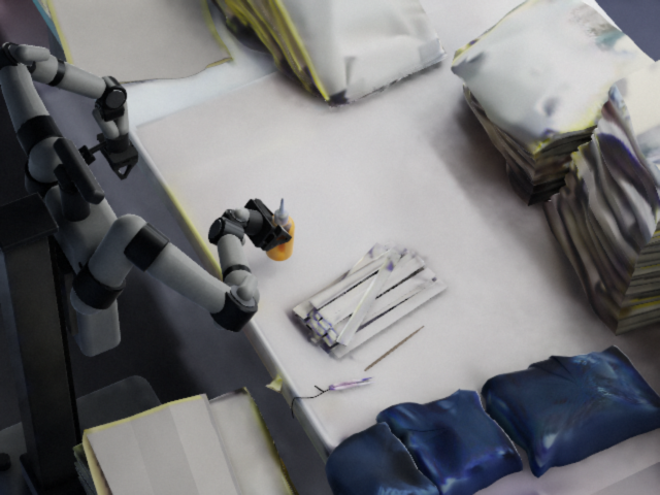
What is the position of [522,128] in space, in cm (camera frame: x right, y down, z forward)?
(45.3, -28.1, 456.7)

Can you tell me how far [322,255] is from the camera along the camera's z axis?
4599 millimetres

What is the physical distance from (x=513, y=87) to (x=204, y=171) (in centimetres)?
78.1

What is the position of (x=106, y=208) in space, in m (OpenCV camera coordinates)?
(-0.472, -0.082, 4.101)

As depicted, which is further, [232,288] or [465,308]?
[465,308]

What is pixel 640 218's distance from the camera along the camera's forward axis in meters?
4.241

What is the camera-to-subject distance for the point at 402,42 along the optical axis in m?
4.938

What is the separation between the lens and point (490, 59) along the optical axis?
4714 mm

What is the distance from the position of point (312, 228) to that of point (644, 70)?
2.859 feet

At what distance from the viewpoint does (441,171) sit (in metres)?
4.773

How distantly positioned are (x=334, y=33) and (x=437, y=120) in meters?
0.339

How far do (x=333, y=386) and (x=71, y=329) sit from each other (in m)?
0.598

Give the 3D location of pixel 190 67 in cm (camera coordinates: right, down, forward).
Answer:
(-35.8, -46.1, 497.0)

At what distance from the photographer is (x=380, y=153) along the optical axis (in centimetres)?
480.8

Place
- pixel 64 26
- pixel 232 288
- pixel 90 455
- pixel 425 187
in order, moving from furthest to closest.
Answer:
pixel 64 26, pixel 425 187, pixel 90 455, pixel 232 288

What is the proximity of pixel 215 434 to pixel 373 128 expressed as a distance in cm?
94.2

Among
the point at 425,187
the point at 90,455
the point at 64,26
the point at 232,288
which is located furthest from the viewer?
the point at 64,26

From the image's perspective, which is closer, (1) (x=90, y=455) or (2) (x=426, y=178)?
(1) (x=90, y=455)

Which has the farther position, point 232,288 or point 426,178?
point 426,178

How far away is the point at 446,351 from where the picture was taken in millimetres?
4429

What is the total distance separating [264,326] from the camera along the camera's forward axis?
446.3cm

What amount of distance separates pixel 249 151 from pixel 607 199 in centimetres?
94.1

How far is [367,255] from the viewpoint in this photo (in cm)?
458.1
